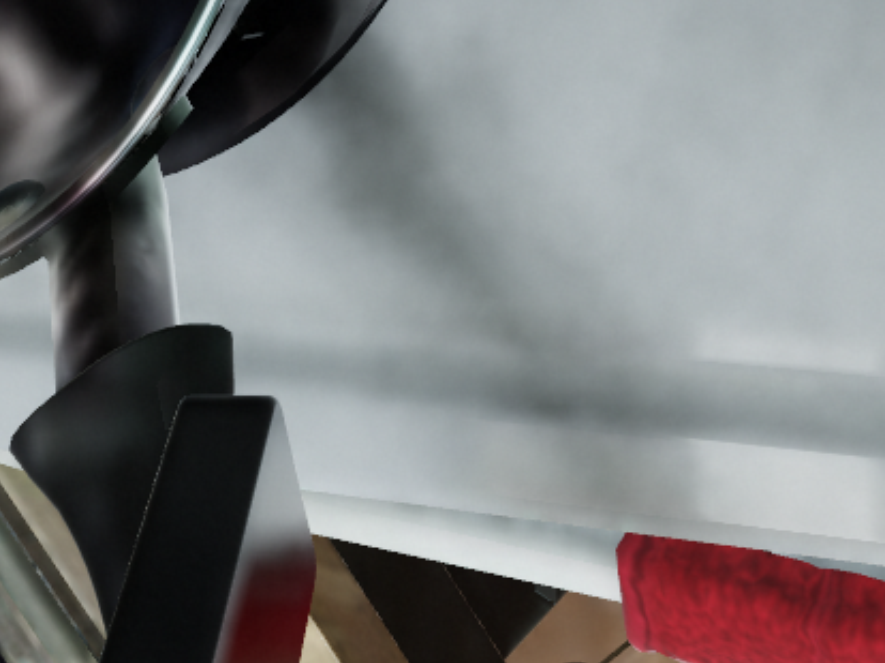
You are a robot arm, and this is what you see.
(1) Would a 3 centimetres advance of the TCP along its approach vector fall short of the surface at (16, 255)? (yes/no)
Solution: Yes.
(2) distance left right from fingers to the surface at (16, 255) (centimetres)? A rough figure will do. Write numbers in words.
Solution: Left by eight centimetres.
